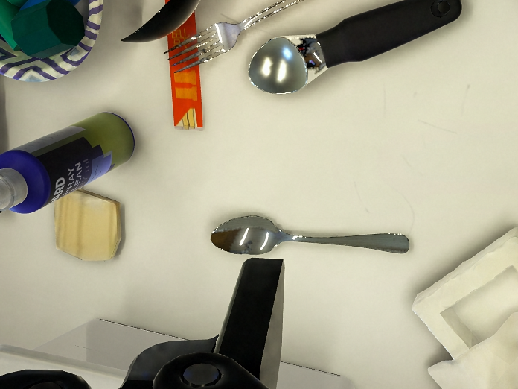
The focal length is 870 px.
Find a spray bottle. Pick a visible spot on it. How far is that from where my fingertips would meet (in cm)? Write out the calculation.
Where the fingertips would meet: pixel (505, 285), depth ≈ 17.1 cm
Spray bottle: pixel (67, 171), depth ≈ 67.9 cm
Forward = object depth − fingertip depth = 67.9 − 17.1 = 50.8 cm
Right of the fingertips ≈ -27.1 cm
Down from the fingertips ≈ -2.4 cm
Distance = √(forward² + right² + down²) = √(50.8² + (-27.1)² + (-2.4)²) = 57.6 cm
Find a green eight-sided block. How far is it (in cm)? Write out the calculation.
Pixel: (62, 30)
Edge pixels: (15, 41), (81, 14)
Size in pixels = √((81 − 15)² + (41 − 14)²) = 71 px
Physical size ≈ 5.6 cm
Depth = focal length × physical size ÷ size in pixels = 870 × 5.6 ÷ 71 = 68.6 cm
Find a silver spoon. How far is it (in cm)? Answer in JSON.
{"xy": [236, 240], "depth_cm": 77.5}
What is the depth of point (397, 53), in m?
0.701
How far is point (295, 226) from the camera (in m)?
0.769
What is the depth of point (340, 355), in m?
0.798
